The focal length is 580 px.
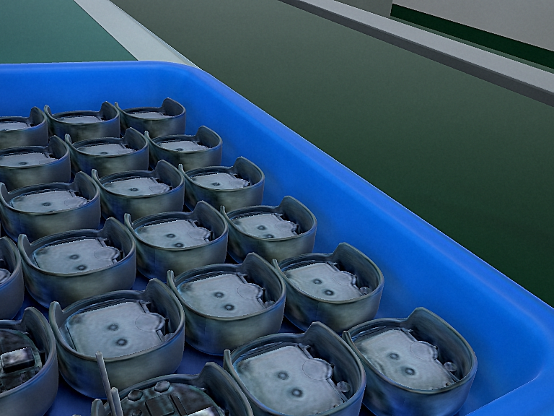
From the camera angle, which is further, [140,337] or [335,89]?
[335,89]

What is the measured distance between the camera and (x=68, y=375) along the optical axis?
114mm

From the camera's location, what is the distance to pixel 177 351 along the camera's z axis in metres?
0.119

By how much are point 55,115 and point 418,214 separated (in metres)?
0.179

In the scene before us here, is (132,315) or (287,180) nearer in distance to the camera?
(132,315)

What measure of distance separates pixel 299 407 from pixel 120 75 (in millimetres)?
175

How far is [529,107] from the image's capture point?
20.25 inches

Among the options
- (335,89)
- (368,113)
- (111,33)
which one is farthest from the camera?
(111,33)

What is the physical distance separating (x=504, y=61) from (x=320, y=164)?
21.11 inches

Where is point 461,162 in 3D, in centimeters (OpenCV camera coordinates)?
(12.1, -3.0, 37.4)

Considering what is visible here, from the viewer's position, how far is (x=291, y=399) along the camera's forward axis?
0.113m

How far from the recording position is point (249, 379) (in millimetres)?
117

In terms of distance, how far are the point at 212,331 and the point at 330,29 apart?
0.702 metres

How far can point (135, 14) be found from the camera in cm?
72.0

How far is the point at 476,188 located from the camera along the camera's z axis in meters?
0.338

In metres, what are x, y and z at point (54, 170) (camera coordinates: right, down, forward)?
(-0.068, -0.012, 0.180)

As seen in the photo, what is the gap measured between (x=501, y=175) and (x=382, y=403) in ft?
0.919

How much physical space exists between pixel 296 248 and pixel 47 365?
0.231ft

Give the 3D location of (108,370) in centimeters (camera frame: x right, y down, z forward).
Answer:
(-3.1, 3.0, 11.0)

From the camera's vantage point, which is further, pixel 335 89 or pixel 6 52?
pixel 335 89

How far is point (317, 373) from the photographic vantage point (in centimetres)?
12.0

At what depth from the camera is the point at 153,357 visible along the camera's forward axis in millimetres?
113

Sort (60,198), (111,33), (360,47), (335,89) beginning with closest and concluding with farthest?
1. (60,198)
2. (335,89)
3. (111,33)
4. (360,47)
